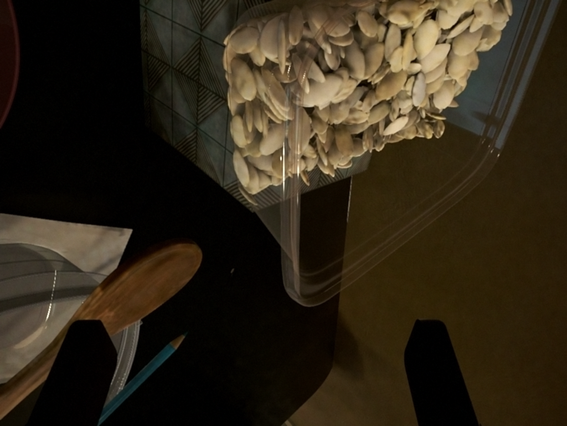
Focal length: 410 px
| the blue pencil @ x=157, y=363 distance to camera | 30.9 cm |
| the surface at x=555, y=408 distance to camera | 49.4 cm |
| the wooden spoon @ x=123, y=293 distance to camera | 24.5 cm |
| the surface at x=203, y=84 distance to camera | 24.0 cm |
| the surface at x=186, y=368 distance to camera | 53.5 cm |
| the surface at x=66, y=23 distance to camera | 24.2 cm |
